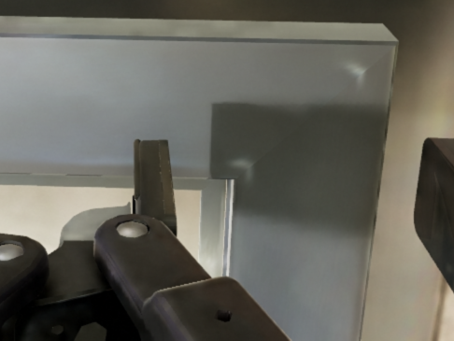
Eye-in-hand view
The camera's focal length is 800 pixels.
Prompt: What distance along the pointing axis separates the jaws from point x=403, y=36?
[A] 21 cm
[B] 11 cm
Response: B

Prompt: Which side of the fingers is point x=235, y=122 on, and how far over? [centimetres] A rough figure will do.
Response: 1 cm to the left

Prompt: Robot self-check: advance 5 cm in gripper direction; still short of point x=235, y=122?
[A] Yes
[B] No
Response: B

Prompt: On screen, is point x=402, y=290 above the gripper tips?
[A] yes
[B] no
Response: B

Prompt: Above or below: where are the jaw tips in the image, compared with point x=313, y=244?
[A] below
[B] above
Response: B

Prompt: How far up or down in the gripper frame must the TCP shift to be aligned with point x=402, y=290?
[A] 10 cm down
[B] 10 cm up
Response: A

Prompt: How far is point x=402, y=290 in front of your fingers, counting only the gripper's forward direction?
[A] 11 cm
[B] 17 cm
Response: A

